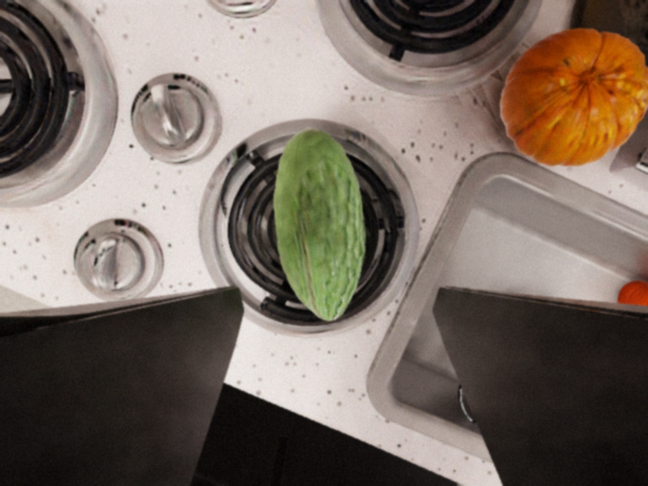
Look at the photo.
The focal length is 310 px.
Camera-to-spot at pixel [150, 134] range in inches? Format: JSON

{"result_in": 7.1}

From the camera, how far is the spot at pixel [519, 252] in inches? Format: JSON

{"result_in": 10.4}

Quick one: how much further out is the dial at [118, 267] than the green bitter melon at [313, 257] in inches? Format: JSON

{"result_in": 1.9}

Calculate the distance from the dial at [118, 267] to the orange pumpkin at [577, 91]. Give it in inches. Format: JSON

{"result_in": 10.0}

If you measured straight from the spot at pixel [366, 64] to the green bitter melon at [313, 257] with a ruler, what would you get in inches? Format: JSON

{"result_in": 4.7}

How far apart are the spot at pixel [132, 317] and the spot at pixel [150, 134] in real space, point to point in inches? Format: JSON

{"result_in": 6.6}

